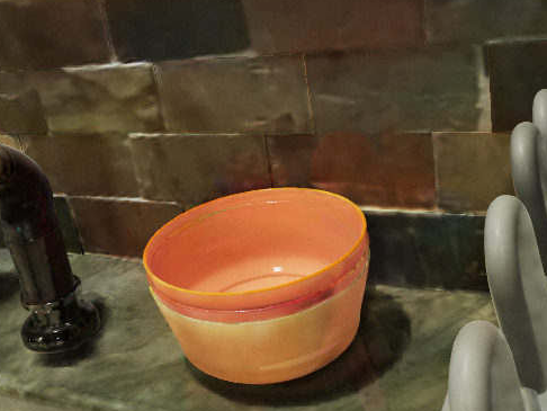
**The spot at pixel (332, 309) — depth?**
14.1 inches.

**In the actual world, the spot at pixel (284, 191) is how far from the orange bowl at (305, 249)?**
1.4 inches.

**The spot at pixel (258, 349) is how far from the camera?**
14.0 inches.

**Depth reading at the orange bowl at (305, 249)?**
17.5 inches.

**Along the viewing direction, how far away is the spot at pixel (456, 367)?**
6.2 inches.

